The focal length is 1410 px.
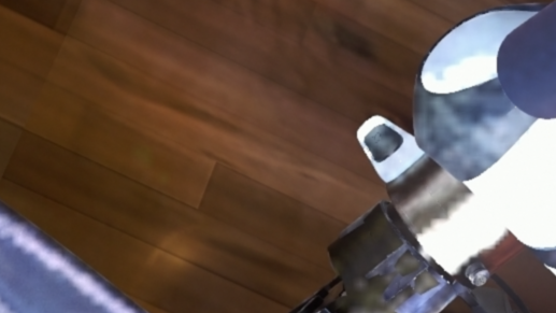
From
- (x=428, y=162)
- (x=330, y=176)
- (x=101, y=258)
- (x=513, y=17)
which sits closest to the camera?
(x=513, y=17)

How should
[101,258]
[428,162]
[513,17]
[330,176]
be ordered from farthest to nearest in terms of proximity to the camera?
[330,176], [101,258], [428,162], [513,17]

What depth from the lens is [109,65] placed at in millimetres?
1481

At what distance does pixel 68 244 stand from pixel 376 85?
403 mm

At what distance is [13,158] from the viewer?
1417 mm

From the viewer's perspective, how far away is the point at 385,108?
1583 millimetres

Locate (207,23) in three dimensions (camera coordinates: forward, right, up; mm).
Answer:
(1535, -77, 145)

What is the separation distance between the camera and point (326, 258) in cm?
150.6

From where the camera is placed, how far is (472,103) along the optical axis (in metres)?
0.715

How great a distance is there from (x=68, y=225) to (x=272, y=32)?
0.324m

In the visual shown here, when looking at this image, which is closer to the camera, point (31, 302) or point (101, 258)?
point (31, 302)

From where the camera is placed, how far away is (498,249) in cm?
85.4

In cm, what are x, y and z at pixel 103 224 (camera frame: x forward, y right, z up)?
(143.0, -17.7, -6.9)

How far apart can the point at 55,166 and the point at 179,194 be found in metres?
0.132

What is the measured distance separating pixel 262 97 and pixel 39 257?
66.9 cm

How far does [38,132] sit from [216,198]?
198 millimetres

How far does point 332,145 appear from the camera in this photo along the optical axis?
154.6 cm

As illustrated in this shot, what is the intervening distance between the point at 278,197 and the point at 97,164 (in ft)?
0.650

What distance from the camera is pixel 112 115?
57.73 inches

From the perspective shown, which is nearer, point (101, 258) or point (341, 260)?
point (341, 260)

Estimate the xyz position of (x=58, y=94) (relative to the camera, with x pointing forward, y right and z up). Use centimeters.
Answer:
(145.2, -22.6, 6.4)

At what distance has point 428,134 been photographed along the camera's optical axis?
0.742 m

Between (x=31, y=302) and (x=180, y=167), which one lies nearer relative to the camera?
(x=31, y=302)
